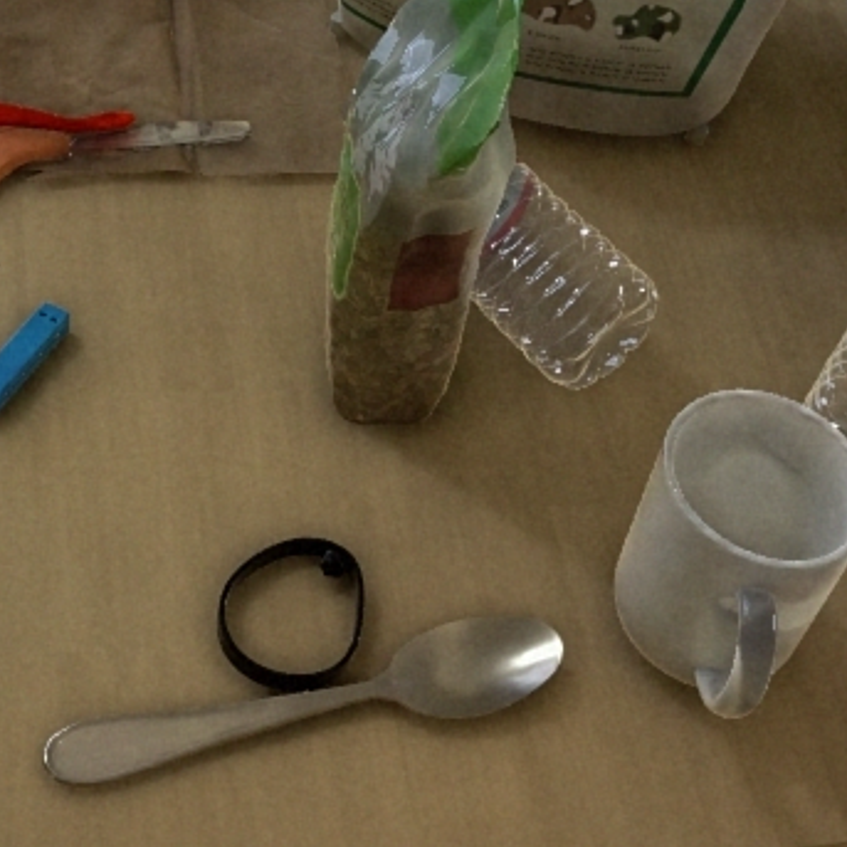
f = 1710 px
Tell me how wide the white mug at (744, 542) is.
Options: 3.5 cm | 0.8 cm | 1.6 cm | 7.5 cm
7.5 cm
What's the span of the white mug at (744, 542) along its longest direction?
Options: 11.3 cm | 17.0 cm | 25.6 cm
11.3 cm
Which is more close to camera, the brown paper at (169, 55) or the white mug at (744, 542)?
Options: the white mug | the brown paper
the white mug
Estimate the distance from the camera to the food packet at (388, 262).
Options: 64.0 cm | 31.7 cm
64.0 cm
